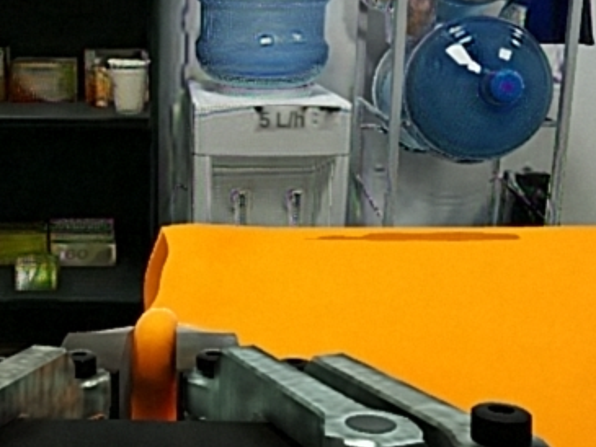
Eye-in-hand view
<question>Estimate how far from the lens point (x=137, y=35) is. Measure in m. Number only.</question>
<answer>1.858</answer>
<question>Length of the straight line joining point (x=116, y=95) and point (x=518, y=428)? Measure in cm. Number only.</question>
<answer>152.9</answer>
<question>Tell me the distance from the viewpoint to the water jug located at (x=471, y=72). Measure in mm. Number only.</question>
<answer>1564</answer>
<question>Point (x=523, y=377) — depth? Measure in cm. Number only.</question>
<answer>23.3</answer>
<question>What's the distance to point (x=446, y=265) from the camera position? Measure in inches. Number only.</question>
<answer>10.6</answer>
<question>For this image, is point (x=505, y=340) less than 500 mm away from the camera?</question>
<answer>yep</answer>
